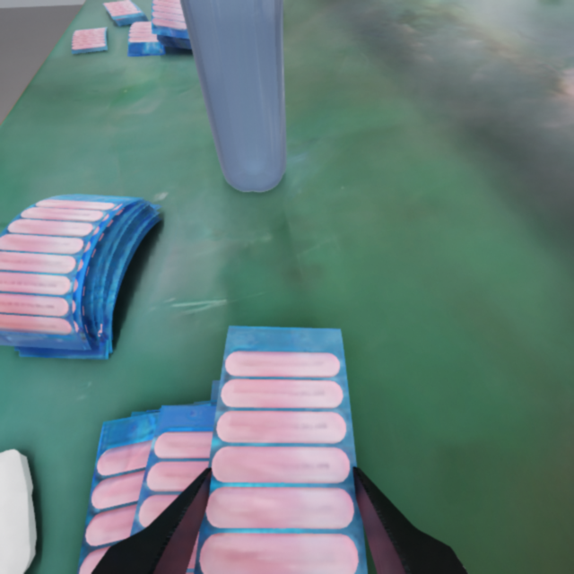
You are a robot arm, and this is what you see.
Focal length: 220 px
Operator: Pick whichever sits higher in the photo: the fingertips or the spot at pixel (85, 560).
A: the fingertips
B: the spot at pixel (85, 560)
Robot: A
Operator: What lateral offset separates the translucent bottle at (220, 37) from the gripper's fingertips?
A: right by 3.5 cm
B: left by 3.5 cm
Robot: B
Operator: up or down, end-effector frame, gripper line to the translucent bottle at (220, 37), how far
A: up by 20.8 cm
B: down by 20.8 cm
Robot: A
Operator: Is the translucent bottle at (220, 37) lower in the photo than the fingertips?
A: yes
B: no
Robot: B
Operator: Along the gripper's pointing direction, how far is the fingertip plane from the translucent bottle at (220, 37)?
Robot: 2.7 cm
